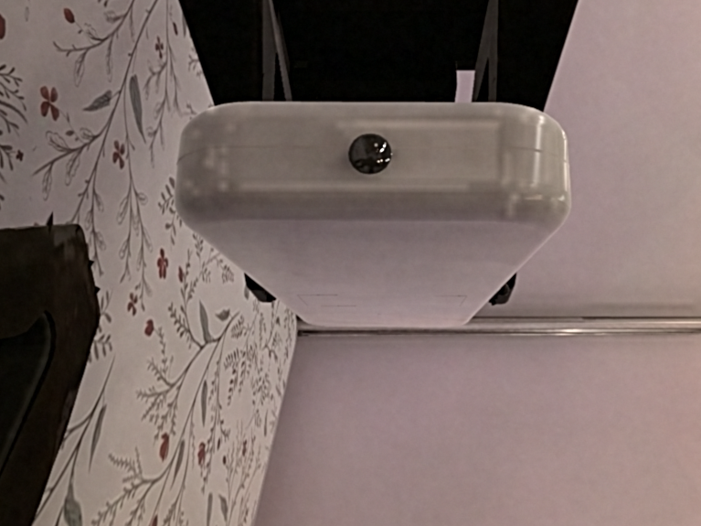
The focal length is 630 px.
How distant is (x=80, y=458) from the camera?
0.915ft

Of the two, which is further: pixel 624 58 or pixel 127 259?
pixel 624 58

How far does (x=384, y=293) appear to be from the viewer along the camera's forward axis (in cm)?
13.7

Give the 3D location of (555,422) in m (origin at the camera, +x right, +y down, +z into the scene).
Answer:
(0.243, 0.188, 0.737)

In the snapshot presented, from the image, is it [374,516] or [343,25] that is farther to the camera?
[374,516]

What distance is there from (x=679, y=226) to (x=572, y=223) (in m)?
0.144

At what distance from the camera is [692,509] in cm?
62.1

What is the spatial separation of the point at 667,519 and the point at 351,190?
0.674m

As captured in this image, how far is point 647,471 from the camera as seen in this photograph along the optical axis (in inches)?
26.19

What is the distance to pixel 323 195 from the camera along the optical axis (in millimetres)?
77

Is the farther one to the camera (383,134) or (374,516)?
(374,516)

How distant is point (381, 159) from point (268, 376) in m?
0.618

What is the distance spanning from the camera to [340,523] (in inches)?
24.89

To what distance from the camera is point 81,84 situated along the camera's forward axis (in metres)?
0.276

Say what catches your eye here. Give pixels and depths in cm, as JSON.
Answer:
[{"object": "white remote control", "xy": [302, 213], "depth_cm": 7.9}]

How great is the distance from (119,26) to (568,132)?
0.595m

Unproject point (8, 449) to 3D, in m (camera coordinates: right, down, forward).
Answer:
(-0.035, 0.019, 0.067)

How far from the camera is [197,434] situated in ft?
1.436
